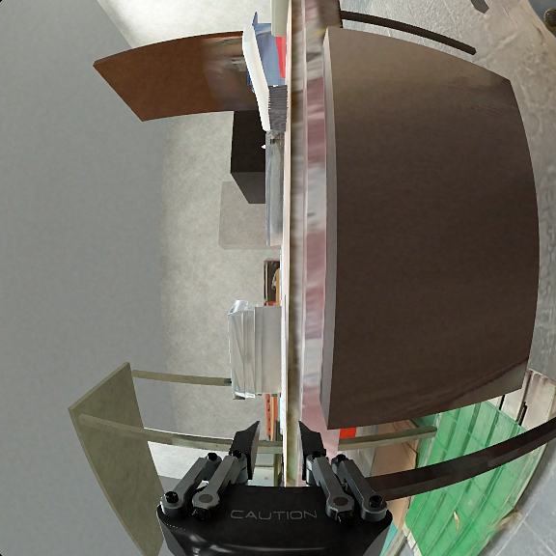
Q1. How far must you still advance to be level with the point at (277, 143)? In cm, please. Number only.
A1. 21.7

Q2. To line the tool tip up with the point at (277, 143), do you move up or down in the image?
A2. up

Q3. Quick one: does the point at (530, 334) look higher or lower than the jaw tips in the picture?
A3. higher

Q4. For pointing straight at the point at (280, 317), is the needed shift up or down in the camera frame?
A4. up

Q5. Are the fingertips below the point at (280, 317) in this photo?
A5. yes

